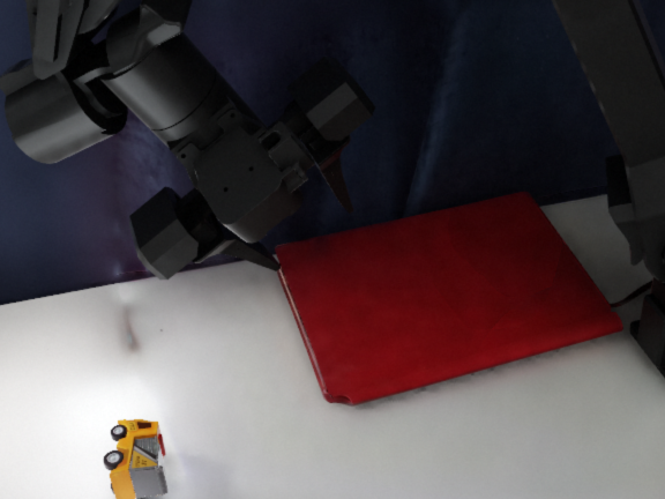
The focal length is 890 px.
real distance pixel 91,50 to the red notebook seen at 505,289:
32.5 cm
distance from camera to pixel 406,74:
69.8 cm
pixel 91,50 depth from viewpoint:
55.1 cm
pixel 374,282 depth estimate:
64.9 cm
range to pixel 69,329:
66.5 cm
